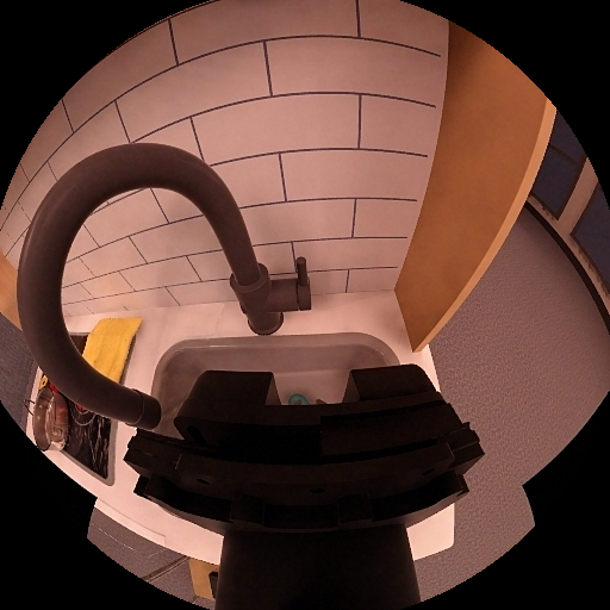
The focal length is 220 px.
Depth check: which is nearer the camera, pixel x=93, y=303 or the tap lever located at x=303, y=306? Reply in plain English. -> Depth-wise, of pixel x=93, y=303 and the tap lever located at x=303, y=306, the nearer is the tap lever located at x=303, y=306.
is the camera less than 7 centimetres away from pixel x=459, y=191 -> No.
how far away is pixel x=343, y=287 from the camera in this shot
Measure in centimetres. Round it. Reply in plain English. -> The range from the camera to pixel x=343, y=287 is 23 centimetres.
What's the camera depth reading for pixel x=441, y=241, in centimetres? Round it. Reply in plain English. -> The camera is separated from pixel x=441, y=241 by 13 centimetres.
